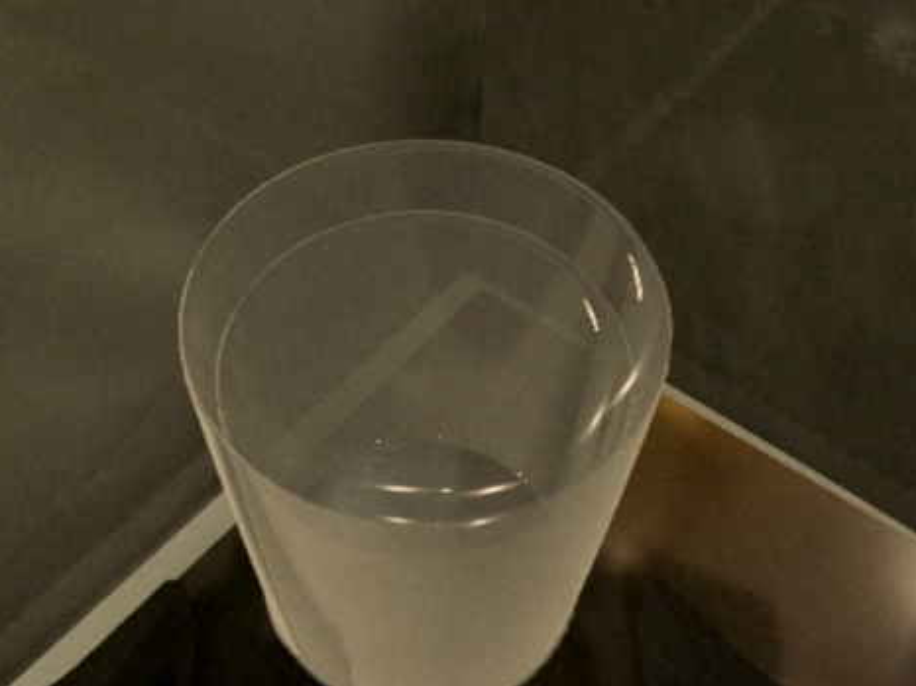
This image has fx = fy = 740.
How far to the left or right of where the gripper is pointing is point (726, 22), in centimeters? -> 6.4 cm to the right.
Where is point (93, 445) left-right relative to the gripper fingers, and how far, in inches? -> About 2.6 in to the left.
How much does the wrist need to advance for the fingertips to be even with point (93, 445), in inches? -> Something like 1.0 in.
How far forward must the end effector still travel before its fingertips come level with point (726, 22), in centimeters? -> Point (726, 22) is 6.6 cm ahead.
